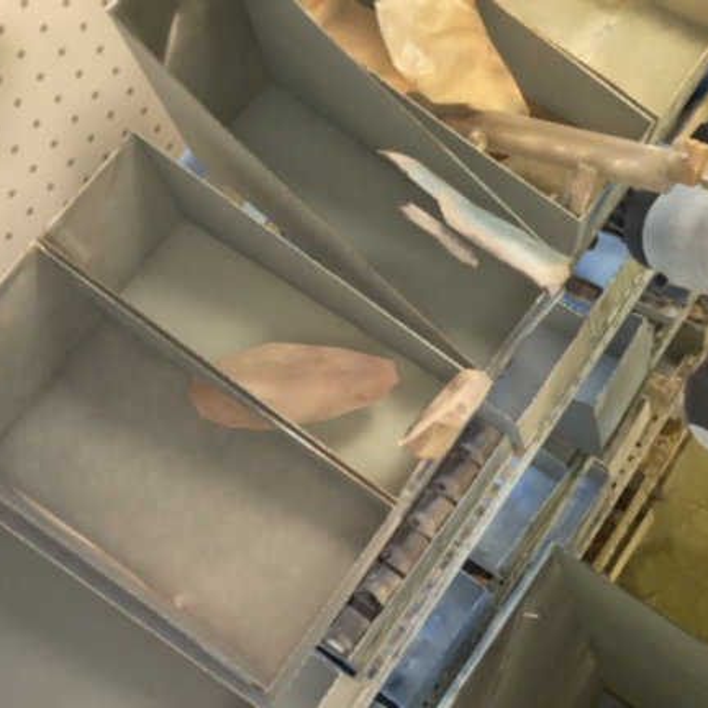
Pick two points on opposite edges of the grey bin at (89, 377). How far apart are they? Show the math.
True size ~ 15.1 cm
Opposite edges: (82, 557), (212, 374)
Apparent size = sqrt((212 - 82)**2 + (557 - 374)**2) = 224 px
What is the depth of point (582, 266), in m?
1.089
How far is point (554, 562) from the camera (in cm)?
103.8
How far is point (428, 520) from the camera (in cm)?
96.2
